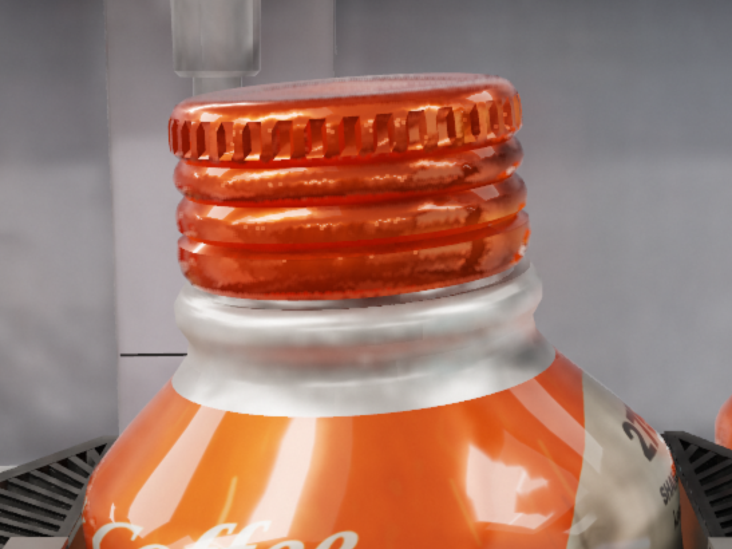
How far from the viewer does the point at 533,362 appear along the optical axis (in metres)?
0.160

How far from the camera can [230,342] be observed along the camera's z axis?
15.4 cm

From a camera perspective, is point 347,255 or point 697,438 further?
point 697,438

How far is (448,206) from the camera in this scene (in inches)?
5.93

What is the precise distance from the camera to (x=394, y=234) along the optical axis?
0.487 ft

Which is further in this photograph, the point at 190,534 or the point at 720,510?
the point at 720,510

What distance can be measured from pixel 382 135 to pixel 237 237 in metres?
0.018

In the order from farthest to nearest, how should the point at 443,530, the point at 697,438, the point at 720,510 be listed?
the point at 697,438
the point at 720,510
the point at 443,530

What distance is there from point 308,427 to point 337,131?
0.029 metres

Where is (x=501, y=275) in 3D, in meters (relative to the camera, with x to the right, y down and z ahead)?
(0.014, 0.000, 0.160)

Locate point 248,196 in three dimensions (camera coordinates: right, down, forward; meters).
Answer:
(-0.012, -0.008, 0.150)

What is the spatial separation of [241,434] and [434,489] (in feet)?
0.067

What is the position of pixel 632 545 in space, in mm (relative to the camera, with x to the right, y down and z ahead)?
(27, 27, 153)

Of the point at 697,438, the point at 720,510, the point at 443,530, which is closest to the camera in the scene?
the point at 443,530

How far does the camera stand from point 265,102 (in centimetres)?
15.0

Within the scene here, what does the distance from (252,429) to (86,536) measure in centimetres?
2.3

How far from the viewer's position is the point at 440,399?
151mm

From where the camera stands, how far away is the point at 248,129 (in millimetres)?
149

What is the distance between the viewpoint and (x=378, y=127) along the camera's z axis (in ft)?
0.483

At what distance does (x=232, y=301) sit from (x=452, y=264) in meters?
0.023

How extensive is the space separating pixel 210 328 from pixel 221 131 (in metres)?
0.020

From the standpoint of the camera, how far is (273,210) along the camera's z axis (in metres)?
0.150
